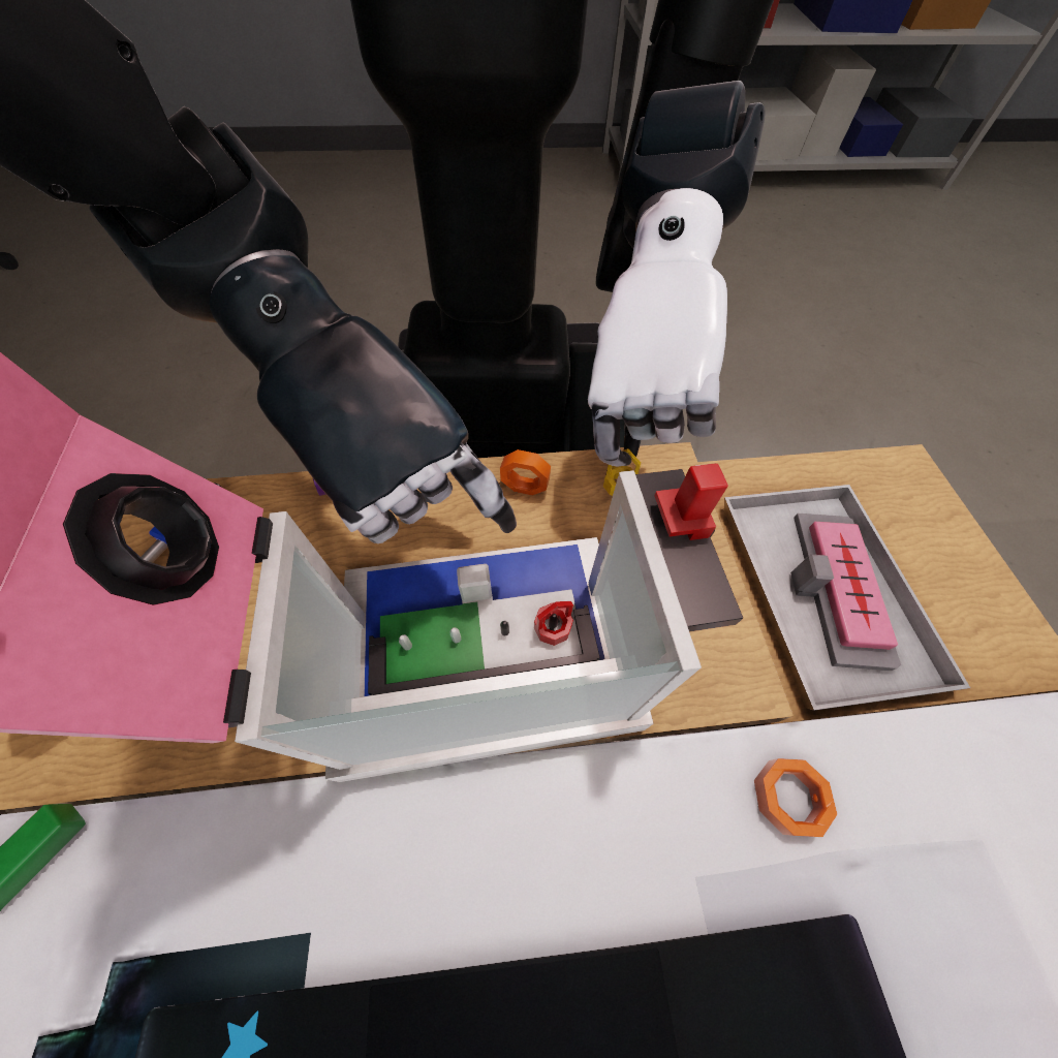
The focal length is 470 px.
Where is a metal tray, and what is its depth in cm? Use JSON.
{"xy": [751, 524], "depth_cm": 44.1}
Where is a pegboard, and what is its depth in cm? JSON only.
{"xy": [466, 640], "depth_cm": 33.0}
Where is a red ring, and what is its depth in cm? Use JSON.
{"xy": [562, 605], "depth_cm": 30.2}
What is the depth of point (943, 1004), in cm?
25.1
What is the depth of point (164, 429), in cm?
143.4
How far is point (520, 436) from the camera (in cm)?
75.7
